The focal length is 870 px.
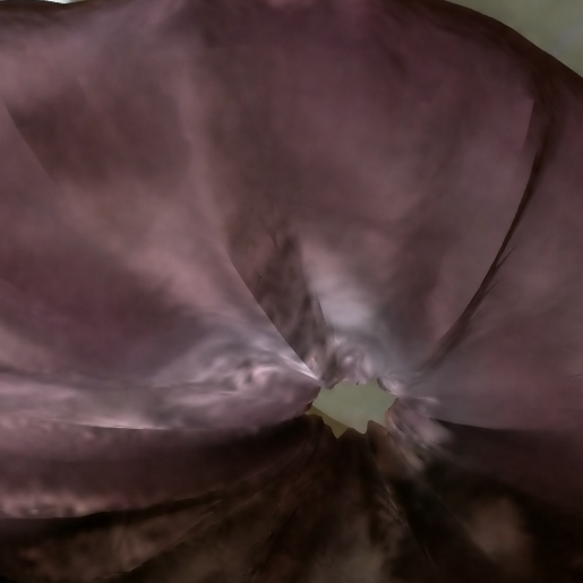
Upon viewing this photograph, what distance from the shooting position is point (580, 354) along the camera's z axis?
0.209 ft

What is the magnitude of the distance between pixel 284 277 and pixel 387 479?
3.0 cm

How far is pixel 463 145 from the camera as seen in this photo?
0.054 metres

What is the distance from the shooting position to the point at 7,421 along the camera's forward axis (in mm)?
73

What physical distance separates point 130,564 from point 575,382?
0.044 m

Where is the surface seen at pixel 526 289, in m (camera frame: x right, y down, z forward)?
(0.017, 0.000, 0.064)

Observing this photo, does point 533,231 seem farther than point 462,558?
No

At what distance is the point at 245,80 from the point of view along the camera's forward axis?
5.3 centimetres

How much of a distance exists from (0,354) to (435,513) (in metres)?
0.044

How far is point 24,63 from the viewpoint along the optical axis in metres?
0.054

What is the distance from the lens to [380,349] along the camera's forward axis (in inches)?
2.71

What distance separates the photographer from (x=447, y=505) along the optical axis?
3.17 inches

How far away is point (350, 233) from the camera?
0.060 meters

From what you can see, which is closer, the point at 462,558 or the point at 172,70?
the point at 172,70

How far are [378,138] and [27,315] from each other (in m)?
0.027

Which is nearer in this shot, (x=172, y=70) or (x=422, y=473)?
(x=172, y=70)

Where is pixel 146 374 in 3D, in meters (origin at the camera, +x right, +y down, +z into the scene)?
(-0.011, 0.006, 0.066)

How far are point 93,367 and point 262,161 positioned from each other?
21 mm

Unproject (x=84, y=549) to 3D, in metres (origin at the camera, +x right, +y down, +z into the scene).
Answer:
(-0.020, 0.025, 0.082)

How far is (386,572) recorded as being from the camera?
0.087 metres
